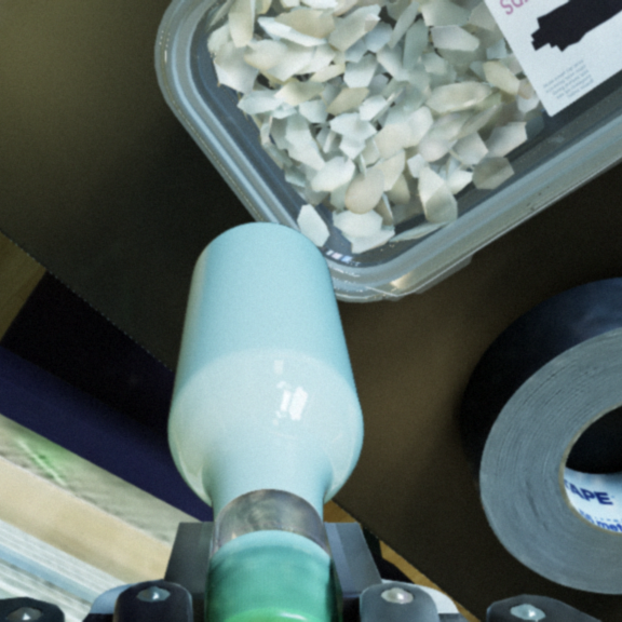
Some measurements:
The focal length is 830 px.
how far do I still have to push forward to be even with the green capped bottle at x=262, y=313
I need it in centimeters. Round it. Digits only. 4
